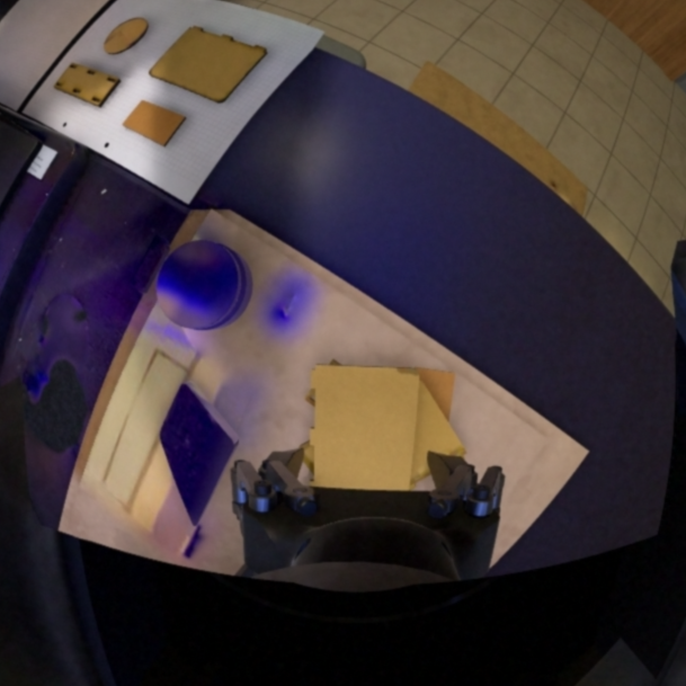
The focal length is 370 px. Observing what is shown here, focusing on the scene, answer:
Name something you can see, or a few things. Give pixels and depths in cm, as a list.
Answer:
- paper sheet [43, 50]: 24.7 cm
- tan notched panel [355, 429]: 24.7 cm
- round wooden disc [131, 28]: 24.6 cm
- dark round jar [201, 300]: 22.0 cm
- laptop stand [27, 233]: 23.9 cm

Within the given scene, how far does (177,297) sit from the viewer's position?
22.0 cm

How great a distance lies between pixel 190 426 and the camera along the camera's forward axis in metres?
0.247

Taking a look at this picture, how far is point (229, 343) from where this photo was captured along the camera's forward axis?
257 mm

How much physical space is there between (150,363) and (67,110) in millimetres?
297

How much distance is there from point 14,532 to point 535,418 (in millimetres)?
313

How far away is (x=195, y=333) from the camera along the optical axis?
257 millimetres

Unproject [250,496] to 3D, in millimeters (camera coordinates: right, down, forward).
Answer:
(-32, 53, 116)

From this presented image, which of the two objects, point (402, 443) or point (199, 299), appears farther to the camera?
point (402, 443)

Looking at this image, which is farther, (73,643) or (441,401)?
(441,401)

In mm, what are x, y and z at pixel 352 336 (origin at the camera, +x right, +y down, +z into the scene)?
(6, -5, 257)

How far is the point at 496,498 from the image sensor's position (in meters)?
0.151

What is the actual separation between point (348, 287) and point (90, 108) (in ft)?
1.071

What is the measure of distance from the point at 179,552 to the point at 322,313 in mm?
246

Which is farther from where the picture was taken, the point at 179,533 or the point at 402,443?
the point at 179,533

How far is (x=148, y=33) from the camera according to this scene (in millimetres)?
251

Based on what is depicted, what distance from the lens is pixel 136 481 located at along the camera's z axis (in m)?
0.263

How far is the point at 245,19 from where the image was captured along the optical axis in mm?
253
